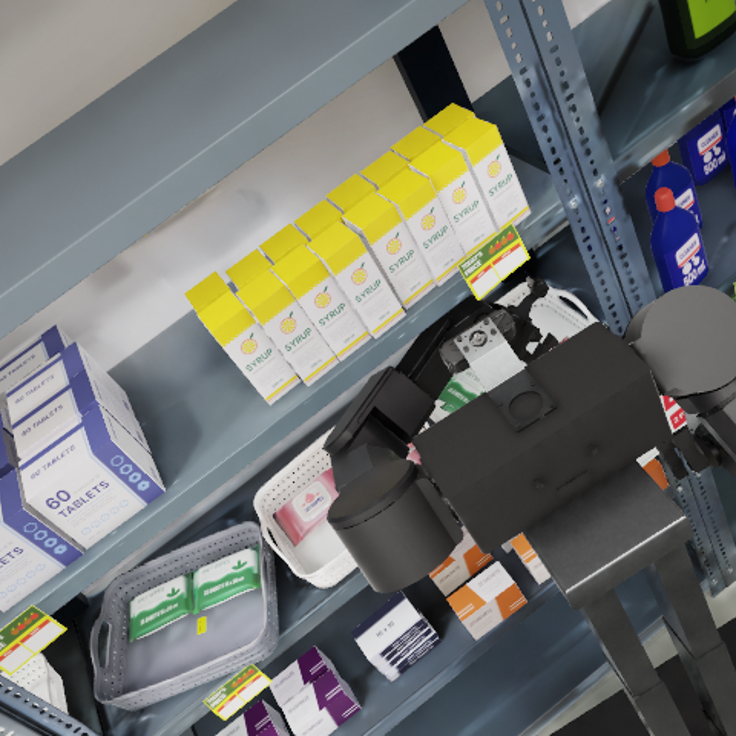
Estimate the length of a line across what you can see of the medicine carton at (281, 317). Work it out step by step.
Actual span ≈ 17.3 cm
Endpoints: (253, 280), (324, 373)
Apparent span = √((324 − 253)² + (373 − 280)²) = 117 px
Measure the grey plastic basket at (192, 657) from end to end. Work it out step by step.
Actual span ≈ 35.4 cm
Endpoints: (90, 655), (275, 581)
Apparent span = √((275 − 90)² + (655 − 581)²) = 199 px
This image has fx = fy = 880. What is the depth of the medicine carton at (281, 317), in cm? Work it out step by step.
Depth = focal length × actual span ÷ apparent span = 880 × 17.3 ÷ 117 = 130.1 cm
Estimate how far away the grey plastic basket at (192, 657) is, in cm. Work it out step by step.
Depth = focal length × actual span ÷ apparent span = 880 × 35.4 ÷ 199 = 156.5 cm
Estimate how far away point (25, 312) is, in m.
1.028
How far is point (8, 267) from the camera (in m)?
1.049
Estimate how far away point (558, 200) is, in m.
1.329
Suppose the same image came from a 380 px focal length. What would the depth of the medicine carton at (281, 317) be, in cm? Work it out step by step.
Depth = focal length × actual span ÷ apparent span = 380 × 17.3 ÷ 117 = 56.2 cm
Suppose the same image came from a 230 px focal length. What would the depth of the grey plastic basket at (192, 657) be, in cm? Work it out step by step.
Depth = focal length × actual span ÷ apparent span = 230 × 35.4 ÷ 199 = 40.9 cm
